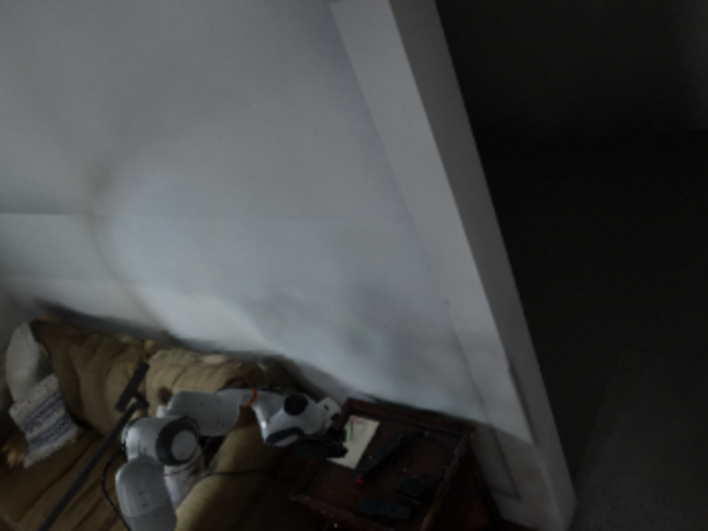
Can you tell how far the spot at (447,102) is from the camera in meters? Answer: It's roughly 1.28 m from the lens.
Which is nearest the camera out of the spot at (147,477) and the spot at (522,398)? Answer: The spot at (147,477).
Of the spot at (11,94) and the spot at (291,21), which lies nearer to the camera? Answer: The closer one is the spot at (291,21).
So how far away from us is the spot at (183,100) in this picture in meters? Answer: That's 1.57 m.
